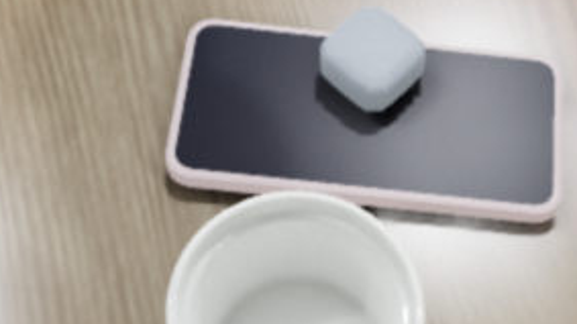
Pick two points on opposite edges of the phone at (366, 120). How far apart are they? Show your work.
Real span ≈ 15.9 cm
Edge pixels: (175, 100), (562, 141)
Span in pixels = √((562 - 175)² + (141 - 100)²) = 389 px
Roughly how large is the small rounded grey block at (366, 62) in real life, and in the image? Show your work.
Real span ≈ 3.8 cm
Edge pixels: (338, 91), (405, 24)
Span in pixels = √((405 - 338)² + (91 - 24)²) = 95 px
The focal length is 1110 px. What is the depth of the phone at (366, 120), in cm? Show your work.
Depth = focal length · real span / span in pixels = 1110 · 15.9 / 389 = 45.4 cm
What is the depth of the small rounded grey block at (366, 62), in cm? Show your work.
Depth = focal length · real span / span in pixels = 1110 · 3.8 / 95 = 44.4 cm
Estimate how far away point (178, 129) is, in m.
0.446
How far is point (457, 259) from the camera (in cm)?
44.4
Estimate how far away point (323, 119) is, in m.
0.453
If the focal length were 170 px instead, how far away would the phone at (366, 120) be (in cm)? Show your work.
Depth = focal length · real span / span in pixels = 170 · 15.9 / 389 = 6.9 cm
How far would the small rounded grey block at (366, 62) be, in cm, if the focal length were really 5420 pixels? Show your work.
Depth = focal length · real span / span in pixels = 5420 · 3.8 / 95 = 216.8 cm
